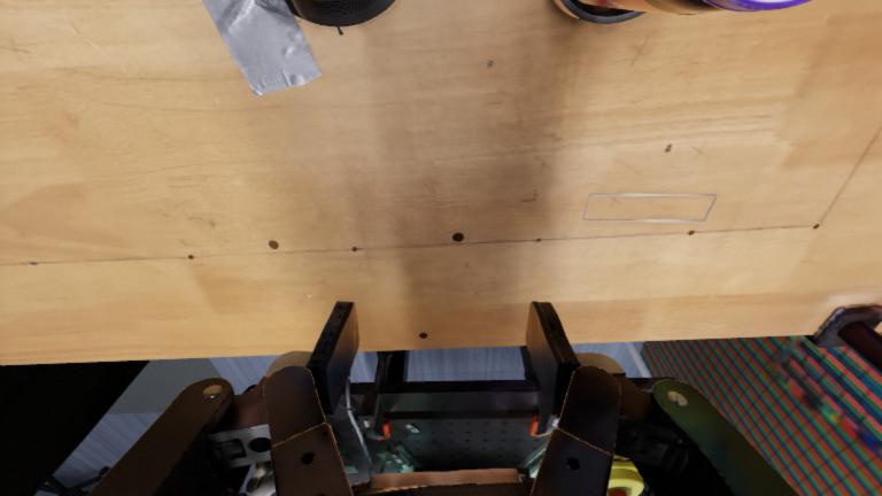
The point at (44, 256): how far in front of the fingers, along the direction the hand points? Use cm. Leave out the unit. 15.8
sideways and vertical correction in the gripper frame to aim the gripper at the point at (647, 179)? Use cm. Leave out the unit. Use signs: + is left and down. [-15.7, -2.0]
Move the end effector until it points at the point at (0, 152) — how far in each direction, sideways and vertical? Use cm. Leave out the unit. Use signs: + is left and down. [+32.0, -4.2]
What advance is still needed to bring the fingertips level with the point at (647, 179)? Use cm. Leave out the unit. 14.4
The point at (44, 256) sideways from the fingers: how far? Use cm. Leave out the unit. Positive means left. +35.2
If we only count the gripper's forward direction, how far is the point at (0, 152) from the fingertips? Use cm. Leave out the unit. 13.8
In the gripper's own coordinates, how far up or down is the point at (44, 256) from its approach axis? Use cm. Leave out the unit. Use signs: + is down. +5.2
